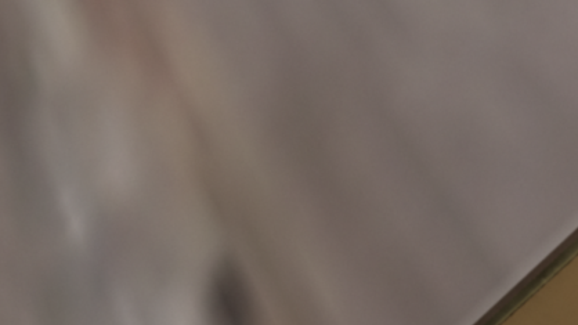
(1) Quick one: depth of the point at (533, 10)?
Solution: 47.9cm.
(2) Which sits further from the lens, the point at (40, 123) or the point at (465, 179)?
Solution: The point at (40, 123).
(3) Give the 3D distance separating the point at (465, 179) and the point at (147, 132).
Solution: 20.8cm.
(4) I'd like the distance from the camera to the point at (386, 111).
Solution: 51.7cm.
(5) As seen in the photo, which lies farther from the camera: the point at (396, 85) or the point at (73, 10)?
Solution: The point at (73, 10).
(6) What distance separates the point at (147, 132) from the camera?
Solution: 62.7cm.
